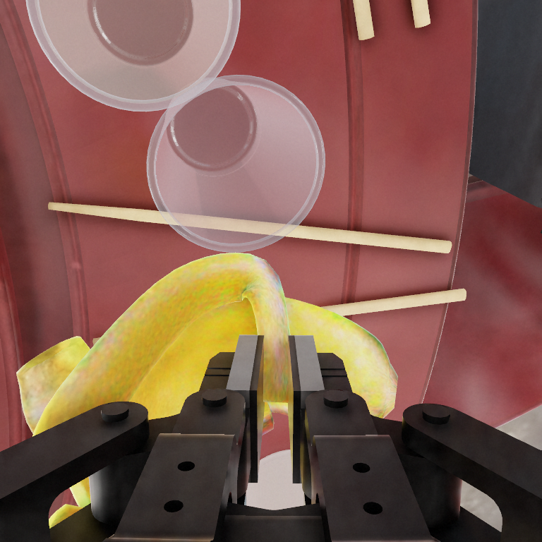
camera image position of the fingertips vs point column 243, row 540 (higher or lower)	Higher
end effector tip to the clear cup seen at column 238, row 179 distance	6 in
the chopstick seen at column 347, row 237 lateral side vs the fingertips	Right
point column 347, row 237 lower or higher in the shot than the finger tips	Higher
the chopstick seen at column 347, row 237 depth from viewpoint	13 in
